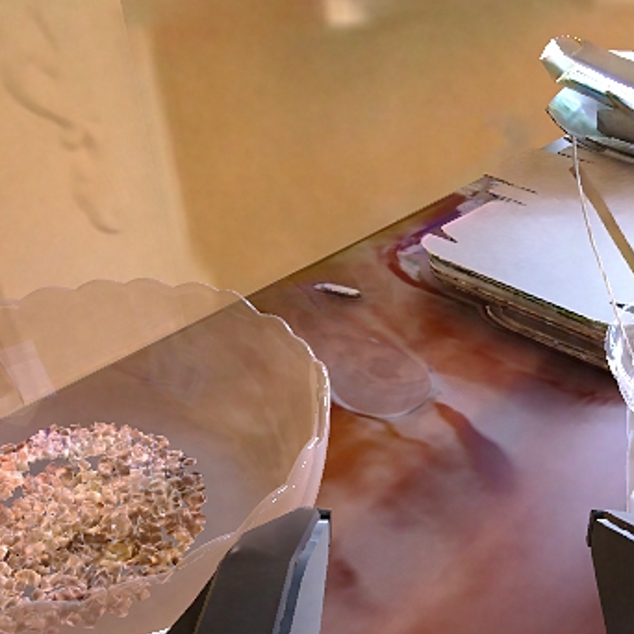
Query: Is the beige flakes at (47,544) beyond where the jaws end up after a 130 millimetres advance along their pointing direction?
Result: Yes
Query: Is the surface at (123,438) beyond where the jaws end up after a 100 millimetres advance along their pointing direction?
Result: Yes
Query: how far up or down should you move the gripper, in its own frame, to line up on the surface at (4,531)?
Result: Down: 4.7 inches
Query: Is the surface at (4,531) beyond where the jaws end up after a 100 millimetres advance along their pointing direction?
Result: Yes
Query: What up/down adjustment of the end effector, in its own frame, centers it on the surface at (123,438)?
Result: Down: 4.1 inches
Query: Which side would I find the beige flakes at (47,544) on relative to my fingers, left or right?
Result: Left
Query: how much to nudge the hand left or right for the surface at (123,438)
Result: Left: 5.9 inches
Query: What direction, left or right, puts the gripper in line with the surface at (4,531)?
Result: Left
